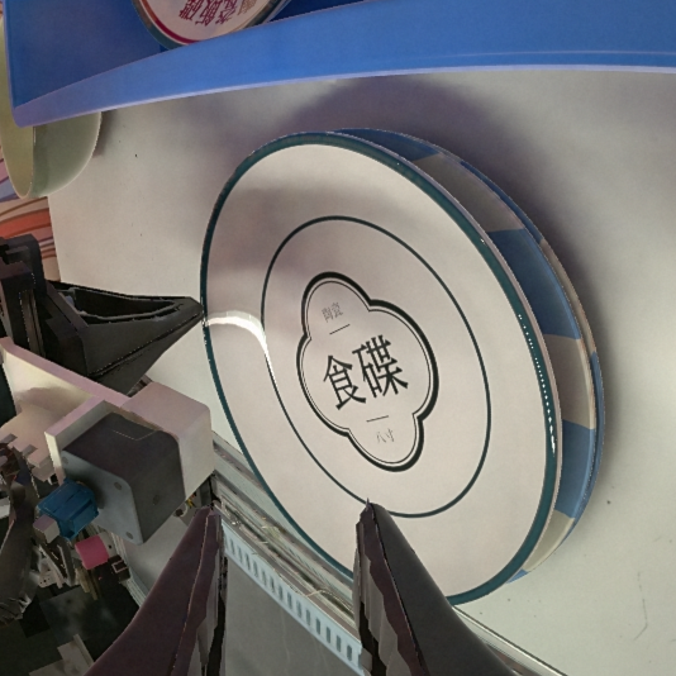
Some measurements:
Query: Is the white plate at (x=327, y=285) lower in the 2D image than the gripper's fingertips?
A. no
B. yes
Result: A. no
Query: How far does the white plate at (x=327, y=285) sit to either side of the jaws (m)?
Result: 0.018m right
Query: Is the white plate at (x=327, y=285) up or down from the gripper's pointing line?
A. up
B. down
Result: B. down
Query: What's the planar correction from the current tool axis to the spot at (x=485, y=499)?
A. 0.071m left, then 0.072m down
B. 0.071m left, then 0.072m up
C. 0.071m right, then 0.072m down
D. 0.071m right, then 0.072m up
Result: C. 0.071m right, then 0.072m down
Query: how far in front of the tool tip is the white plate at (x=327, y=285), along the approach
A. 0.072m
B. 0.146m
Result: B. 0.146m
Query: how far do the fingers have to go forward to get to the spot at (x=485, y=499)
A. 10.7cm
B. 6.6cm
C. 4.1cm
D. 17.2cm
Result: B. 6.6cm
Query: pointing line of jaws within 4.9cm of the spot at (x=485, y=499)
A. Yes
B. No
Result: B. No
